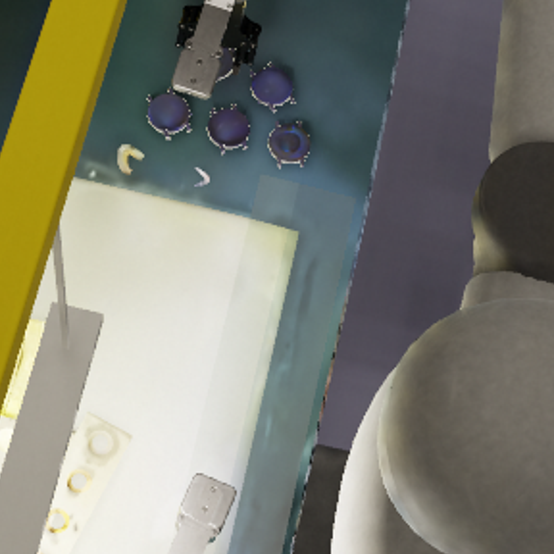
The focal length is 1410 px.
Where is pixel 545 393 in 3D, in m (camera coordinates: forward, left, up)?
(0.722, -0.138, -0.060)

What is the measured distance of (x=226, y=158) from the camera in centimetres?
161.1

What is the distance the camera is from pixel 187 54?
1.421 metres

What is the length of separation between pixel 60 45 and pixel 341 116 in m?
1.019

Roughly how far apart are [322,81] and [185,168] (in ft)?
0.647

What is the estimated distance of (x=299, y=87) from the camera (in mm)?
1649

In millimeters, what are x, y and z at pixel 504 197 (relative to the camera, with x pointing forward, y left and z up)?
(1050, -172, 60)

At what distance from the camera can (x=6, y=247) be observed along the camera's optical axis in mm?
611

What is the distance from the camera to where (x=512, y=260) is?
1.041 m

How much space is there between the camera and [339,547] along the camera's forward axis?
107.3cm

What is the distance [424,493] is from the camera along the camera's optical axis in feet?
2.476

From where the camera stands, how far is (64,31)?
645 mm

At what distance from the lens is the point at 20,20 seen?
5.388 ft

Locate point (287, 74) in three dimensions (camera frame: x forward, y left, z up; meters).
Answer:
(1.653, -0.012, 0.240)
